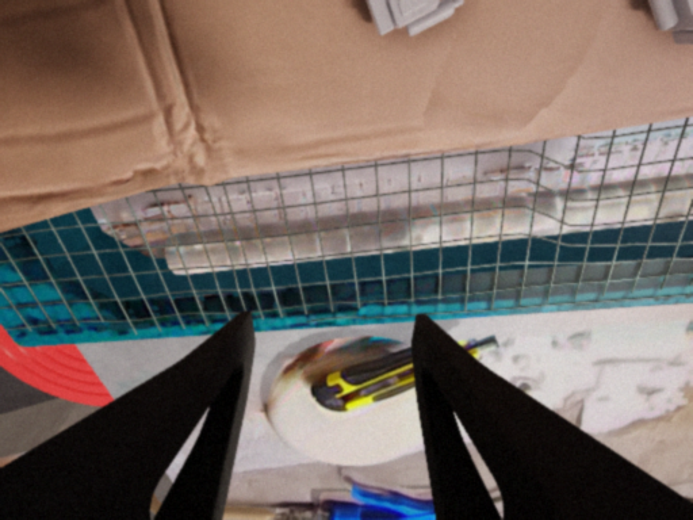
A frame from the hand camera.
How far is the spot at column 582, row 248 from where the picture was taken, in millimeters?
about 229 millimeters
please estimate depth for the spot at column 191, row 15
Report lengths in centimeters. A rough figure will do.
about 15 centimeters
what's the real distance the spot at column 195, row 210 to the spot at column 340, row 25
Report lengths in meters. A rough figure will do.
about 0.15 meters
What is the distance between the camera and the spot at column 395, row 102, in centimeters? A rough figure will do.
about 16 centimeters
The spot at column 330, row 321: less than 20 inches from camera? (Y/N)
Y
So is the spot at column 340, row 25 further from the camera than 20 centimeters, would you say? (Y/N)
N
